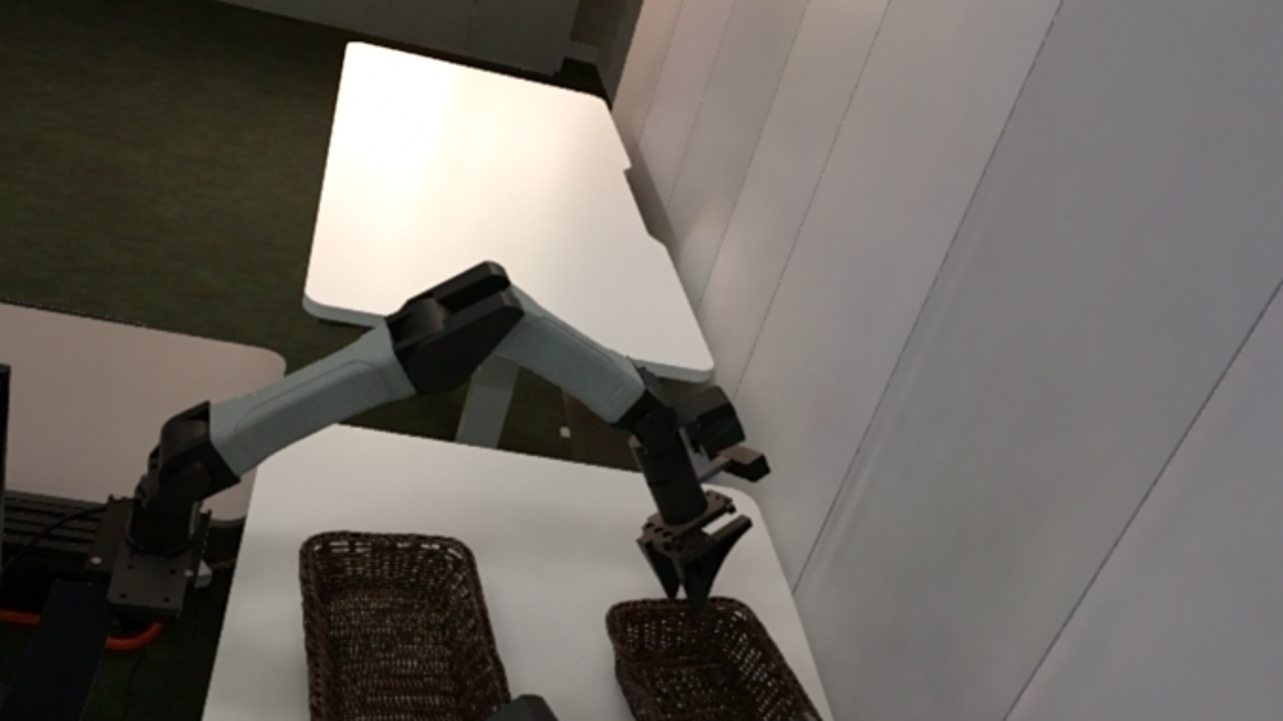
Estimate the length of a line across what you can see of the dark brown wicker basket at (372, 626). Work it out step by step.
Real size ≈ 19.6 cm
Endpoints: (302, 626), (491, 626)
Size in pixels = 491 - 302 = 189 px
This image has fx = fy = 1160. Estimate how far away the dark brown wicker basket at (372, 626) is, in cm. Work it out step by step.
Distance from the camera = focal length × real size / size in pixels = 1160 × 19.6 / 189 = 120.3 cm
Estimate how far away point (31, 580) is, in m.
2.058
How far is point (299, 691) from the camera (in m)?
1.163
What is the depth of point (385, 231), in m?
2.098
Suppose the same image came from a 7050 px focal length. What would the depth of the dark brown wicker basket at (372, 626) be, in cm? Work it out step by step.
Distance from the camera = focal length × real size / size in pixels = 7050 × 19.6 / 189 = 731.1 cm
